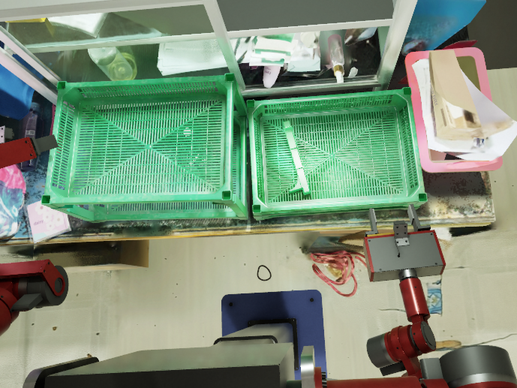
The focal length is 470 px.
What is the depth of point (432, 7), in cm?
127.4
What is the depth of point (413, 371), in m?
0.86
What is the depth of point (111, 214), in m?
1.28
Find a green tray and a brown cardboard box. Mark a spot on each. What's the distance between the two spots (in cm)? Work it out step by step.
Green tray: pixel (226, 190), depth ≈ 100.7 cm
Brown cardboard box: pixel (451, 97), depth ≈ 106.4 cm
Difference in the image plane ≈ 54.1 cm
Depth difference = 106.4 - 100.7 = 5.7 cm
Straight-line distance = sqrt(difference in the image plane^2 + depth difference^2) = sqrt(54.1^2 + 5.7^2) = 54.4 cm
